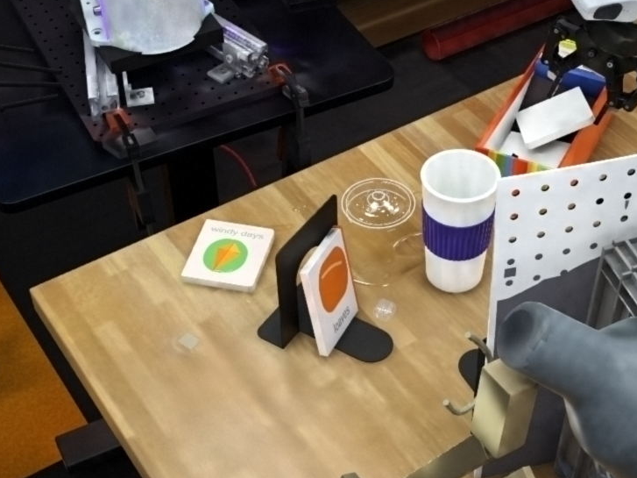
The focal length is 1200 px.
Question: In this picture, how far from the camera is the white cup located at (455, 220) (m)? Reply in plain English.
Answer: It's about 1.35 m away.

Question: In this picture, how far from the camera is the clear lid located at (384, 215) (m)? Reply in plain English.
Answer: It's about 1.52 m away.

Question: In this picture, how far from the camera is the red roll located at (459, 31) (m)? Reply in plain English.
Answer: It's about 2.96 m away.

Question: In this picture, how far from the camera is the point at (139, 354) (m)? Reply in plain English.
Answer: It's about 1.39 m away.

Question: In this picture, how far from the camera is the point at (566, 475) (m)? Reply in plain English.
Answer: It's about 1.22 m away.

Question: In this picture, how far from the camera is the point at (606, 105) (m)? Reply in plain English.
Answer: It's about 1.47 m away.

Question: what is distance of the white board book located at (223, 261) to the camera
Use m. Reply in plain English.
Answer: 1.48 m, roughly.

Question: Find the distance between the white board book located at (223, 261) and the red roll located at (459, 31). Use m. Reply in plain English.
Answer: About 1.64 m apart.

